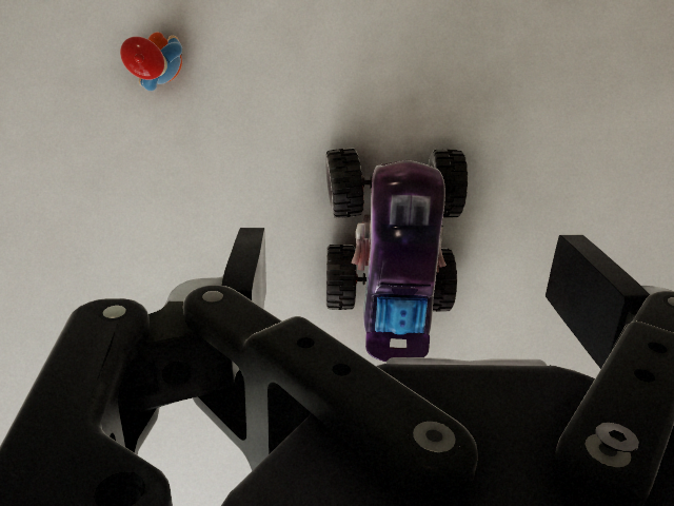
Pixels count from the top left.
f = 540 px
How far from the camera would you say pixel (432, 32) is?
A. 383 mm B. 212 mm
B
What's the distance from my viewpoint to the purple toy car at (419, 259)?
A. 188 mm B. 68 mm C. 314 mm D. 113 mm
A
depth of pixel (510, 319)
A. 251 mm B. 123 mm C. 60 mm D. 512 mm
A
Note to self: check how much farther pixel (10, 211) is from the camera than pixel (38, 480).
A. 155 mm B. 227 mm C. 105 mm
A
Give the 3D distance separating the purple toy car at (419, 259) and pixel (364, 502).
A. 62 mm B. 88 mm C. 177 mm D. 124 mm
D
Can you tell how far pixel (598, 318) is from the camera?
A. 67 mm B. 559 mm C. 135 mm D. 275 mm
C
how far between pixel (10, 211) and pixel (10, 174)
15 mm.
